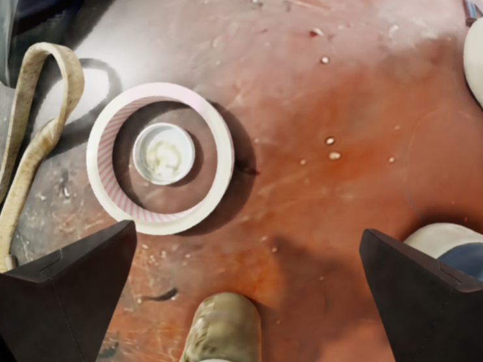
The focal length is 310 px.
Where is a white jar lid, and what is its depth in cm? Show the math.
Pixel: (156, 147)
Edges: (164, 123), (164, 184)
Apparent span = 184 - 123 = 61 px
Physical span ≈ 4.0 cm
Depth = focal length × physical span / apparent span = 310 × 4.0 / 61 = 20.3 cm
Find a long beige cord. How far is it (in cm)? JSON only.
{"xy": [8, 215], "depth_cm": 21.1}
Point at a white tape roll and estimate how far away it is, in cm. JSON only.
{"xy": [98, 152], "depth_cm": 18.1}
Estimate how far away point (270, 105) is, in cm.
18.8
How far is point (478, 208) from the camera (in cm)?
19.3
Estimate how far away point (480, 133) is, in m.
0.179
